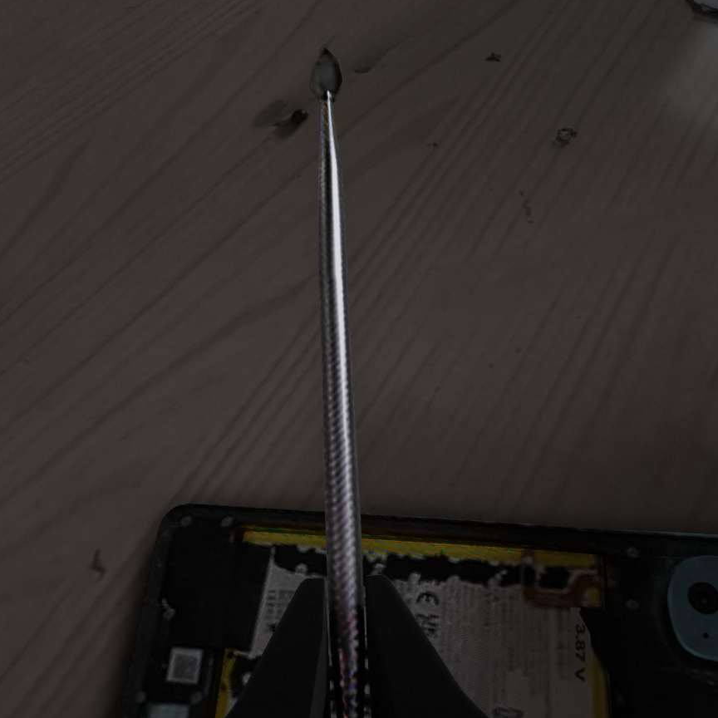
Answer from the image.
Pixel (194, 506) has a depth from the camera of 188 mm.
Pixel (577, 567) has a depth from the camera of 174 mm.
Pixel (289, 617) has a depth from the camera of 92 mm.
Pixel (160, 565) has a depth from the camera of 182 mm.
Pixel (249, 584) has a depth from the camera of 177 mm.
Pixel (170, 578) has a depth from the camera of 179 mm.
